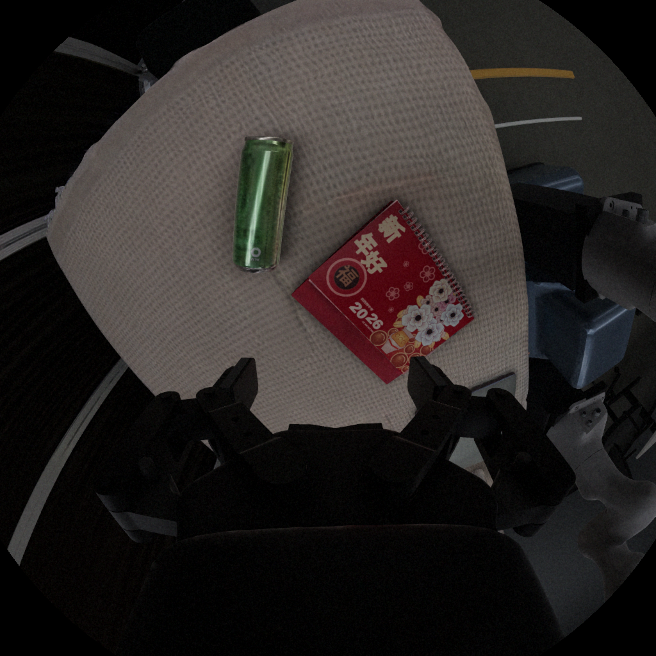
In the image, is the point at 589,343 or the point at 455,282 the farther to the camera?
the point at 589,343

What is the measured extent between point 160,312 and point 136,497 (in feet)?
1.26

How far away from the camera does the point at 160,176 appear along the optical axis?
0.26 m

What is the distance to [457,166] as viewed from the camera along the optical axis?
0.842 ft

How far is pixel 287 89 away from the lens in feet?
0.71

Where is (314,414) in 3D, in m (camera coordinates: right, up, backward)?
(-0.024, -0.156, -0.469)

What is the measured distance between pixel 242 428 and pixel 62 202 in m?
0.52

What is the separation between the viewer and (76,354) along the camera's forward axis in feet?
1.61

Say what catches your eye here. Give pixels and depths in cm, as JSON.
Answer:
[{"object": "green can", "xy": [266, 180], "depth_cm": 22.9}, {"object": "red booklet", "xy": [374, 275], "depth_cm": 31.6}]

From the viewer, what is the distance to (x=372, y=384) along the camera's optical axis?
430mm

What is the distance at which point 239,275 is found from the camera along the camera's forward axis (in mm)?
337

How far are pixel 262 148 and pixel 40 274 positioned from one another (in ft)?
2.00

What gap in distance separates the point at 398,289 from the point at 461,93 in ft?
0.89

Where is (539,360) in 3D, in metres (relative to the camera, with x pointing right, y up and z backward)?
(0.648, -0.101, -0.641)

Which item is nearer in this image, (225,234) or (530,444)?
(530,444)

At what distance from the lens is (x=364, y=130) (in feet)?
0.80

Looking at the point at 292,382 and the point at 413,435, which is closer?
the point at 413,435

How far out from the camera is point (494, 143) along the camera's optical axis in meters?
0.23
